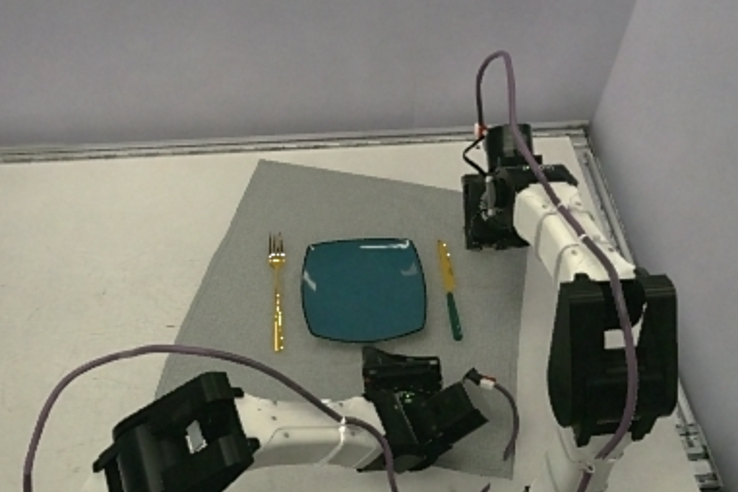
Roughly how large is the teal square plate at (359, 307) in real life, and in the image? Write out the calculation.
Real span ≈ 19.1 cm
Opposite edges: (300, 290), (425, 290)
Span in pixels = 425 − 300 = 125 px
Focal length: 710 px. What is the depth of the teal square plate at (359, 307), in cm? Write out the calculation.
Depth = focal length × real span / span in pixels = 710 × 19.1 / 125 = 108.5 cm
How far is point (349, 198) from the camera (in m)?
1.219
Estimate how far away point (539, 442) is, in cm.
97.5
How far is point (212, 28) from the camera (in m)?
1.118
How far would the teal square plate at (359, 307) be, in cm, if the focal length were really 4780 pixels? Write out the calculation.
Depth = focal length × real span / span in pixels = 4780 × 19.1 / 125 = 730.4 cm
